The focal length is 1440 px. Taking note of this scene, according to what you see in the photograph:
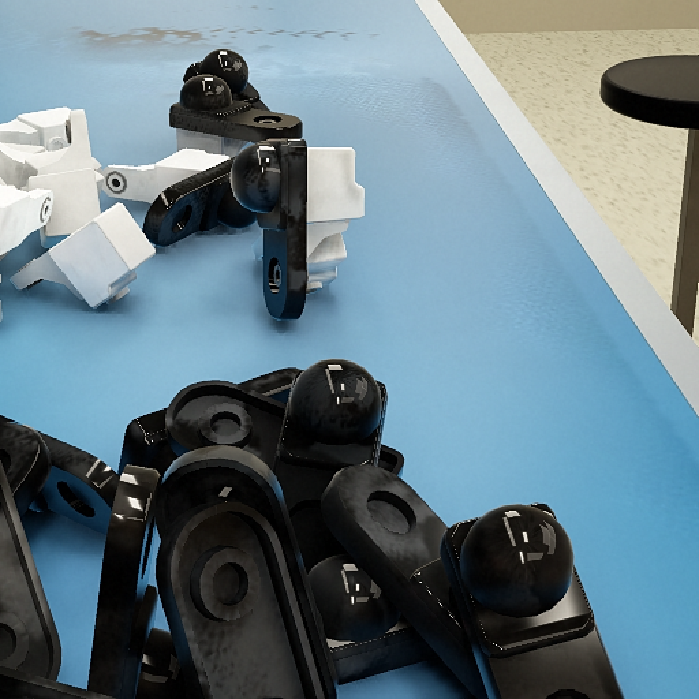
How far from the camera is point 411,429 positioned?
1.227ft

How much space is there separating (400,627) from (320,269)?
188 mm

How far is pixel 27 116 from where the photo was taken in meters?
0.582

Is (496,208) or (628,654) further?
(496,208)

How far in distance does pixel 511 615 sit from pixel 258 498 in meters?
0.049

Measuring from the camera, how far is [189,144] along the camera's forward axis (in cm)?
56.1

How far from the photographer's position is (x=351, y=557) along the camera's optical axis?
0.931ft

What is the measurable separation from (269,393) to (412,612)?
8.9 cm

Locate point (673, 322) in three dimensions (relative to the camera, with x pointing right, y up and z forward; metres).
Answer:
(0.099, 0.008, 0.442)

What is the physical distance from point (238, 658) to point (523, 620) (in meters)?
0.051

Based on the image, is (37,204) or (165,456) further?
(37,204)

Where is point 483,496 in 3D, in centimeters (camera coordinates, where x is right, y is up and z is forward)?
(3.2, -3.5, 34.3)

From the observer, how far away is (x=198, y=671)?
9.18 inches

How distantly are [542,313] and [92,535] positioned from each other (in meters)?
0.174

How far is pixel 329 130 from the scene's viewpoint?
24.74 inches

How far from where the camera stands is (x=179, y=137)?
0.562m

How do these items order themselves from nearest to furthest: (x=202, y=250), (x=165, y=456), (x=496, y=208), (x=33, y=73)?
(x=165, y=456), (x=202, y=250), (x=496, y=208), (x=33, y=73)

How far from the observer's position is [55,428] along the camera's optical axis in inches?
14.76

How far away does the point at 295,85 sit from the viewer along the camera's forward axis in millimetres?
700

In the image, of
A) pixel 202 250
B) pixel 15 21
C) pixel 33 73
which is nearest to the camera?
pixel 202 250

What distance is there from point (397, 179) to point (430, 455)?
0.224 m

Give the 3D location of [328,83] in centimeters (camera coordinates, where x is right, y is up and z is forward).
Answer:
(-1.0, 12.9, 70.2)

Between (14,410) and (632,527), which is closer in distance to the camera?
(632,527)
